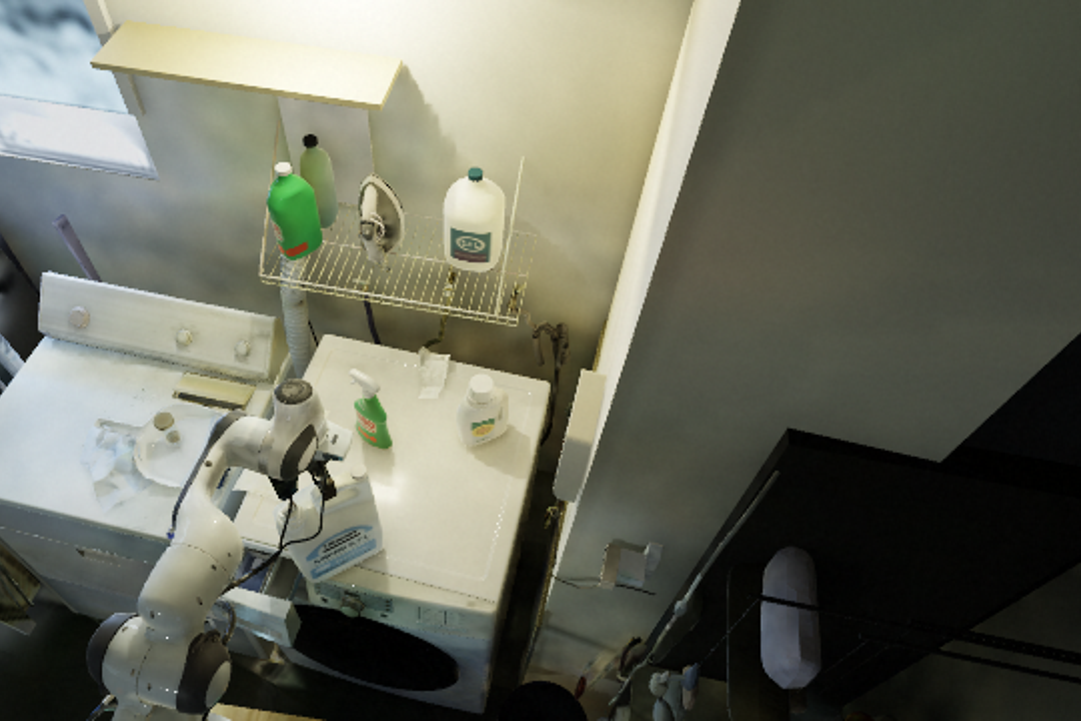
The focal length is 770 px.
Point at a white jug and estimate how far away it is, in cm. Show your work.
Location: (473, 227)
Opposite edges: (444, 224), (504, 224)
Size in the image = 504 − 444 = 60 px
Physical size ≈ 15.0 cm
Depth = focal length × physical size / size in the image = 770 × 15.0 / 60 = 192.5 cm
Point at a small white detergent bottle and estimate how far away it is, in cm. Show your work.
Location: (491, 419)
Opposite edges: (456, 423), (508, 410)
Size in the image = √((508 − 456)² + (423 − 410)²) = 54 px
Physical size ≈ 13.7 cm
Depth = focal length × physical size / size in the image = 770 × 13.7 / 54 = 195.4 cm
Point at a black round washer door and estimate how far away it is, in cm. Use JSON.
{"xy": [351, 647], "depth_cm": 203.1}
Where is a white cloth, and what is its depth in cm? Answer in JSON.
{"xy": [101, 445], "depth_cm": 209.2}
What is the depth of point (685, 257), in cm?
84.6
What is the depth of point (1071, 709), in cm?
104.7
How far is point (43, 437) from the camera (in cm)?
213.0
